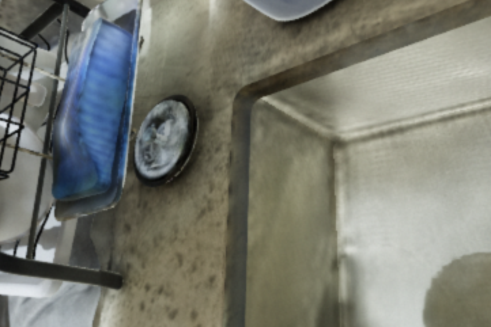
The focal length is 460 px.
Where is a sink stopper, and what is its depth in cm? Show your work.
Location: (153, 167)
Endpoints: (147, 185), (183, 95)
Span in pixels = sqrt((183 - 147)^2 + (185 - 95)^2) = 97 px
True span ≈ 8.1 cm
Depth = focal length * true span / span in pixels = 460 * 8.1 / 97 = 38.4 cm
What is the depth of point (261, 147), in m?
0.37
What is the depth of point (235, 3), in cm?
37.4
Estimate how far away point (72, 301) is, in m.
0.41
